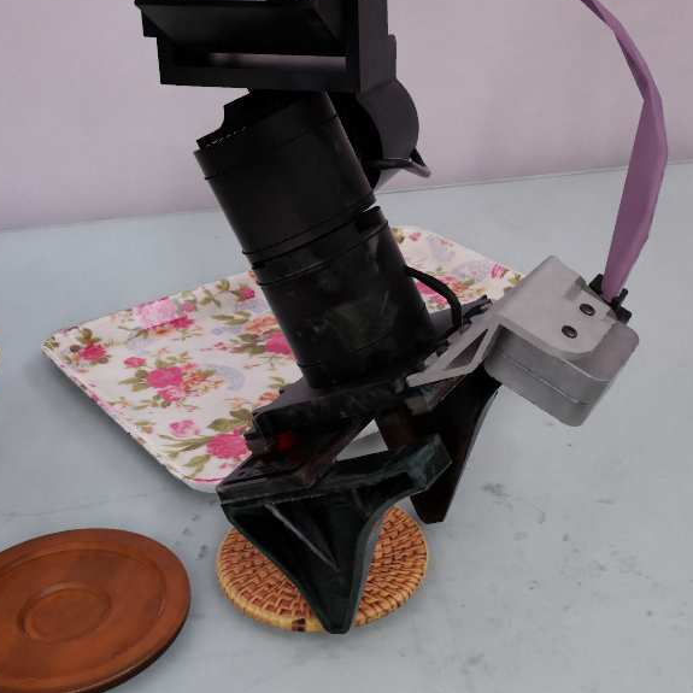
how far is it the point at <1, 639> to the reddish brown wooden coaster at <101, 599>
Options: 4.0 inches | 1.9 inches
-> 1.9 inches
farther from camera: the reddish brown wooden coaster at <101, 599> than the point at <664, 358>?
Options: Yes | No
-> No
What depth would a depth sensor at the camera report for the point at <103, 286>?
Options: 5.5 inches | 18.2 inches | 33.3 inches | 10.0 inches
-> 33.3 inches
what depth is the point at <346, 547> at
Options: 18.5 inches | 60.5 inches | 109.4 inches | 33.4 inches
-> 18.5 inches
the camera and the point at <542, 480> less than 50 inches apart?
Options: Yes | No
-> Yes
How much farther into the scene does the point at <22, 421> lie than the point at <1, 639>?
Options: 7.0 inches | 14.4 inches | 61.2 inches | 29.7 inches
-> 7.0 inches
